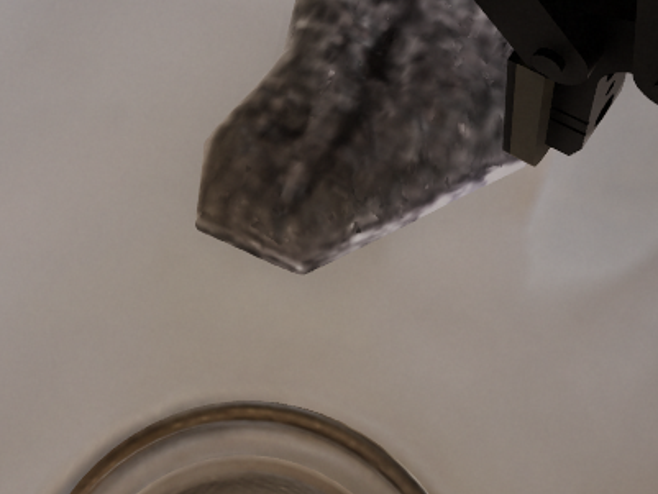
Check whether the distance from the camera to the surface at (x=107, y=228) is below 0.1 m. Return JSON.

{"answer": false}

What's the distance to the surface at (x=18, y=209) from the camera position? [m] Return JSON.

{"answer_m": 0.247}

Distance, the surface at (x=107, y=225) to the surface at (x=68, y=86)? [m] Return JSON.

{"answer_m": 0.051}

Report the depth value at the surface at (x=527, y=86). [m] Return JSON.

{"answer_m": 0.146}

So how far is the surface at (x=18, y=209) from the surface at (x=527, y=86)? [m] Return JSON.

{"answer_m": 0.160}

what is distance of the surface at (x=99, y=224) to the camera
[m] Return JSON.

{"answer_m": 0.246}

